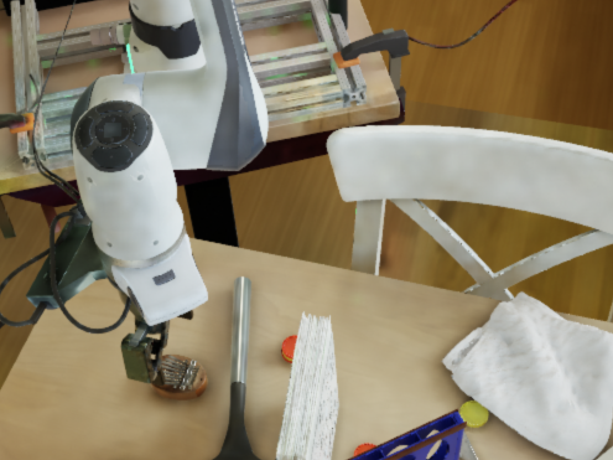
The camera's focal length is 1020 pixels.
range the surface at [273, 217] to the white cloth at [546, 380]:
1.25 meters
the chair at [411, 169]/the surface at [554, 98] farther from lens:
the surface at [554, 98]
the surface at [261, 350] distance from lens:
1.22 meters
distance the chair at [411, 169] to the surface at [261, 350]:
0.28 meters
the surface at [273, 217] or the surface at [339, 357] farther away:
the surface at [273, 217]
distance from camera to the surface at [155, 442]:
1.15 meters
est. distance the surface at [339, 357] to the surface at [507, 137]:
0.32 meters
